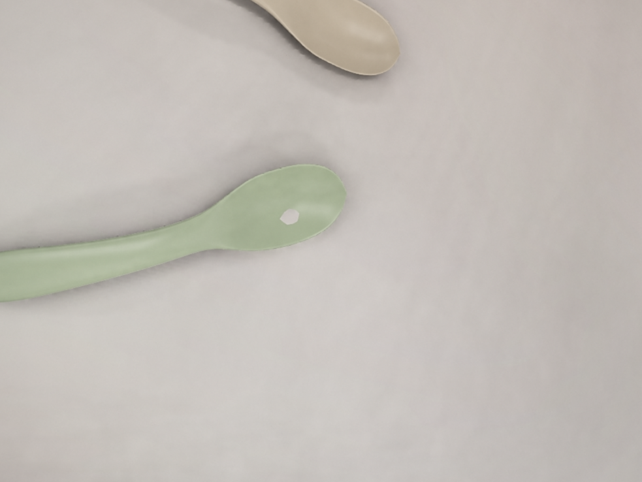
Query: camera distance: the cream spoon at (356,29) less than pixel (185,217)?
Result: Nope
Query: camera distance: pixel (535,398) less than the light green spoon at (326,194)?
Result: Nope
Query: Find the distance between pixel (240,150) and the cream spoon at (356,29). Use cm. Digits only.
Result: 8.9
Query: How much distance separates the camera from pixel (240,150) in cm? Digits only.
Result: 26.6
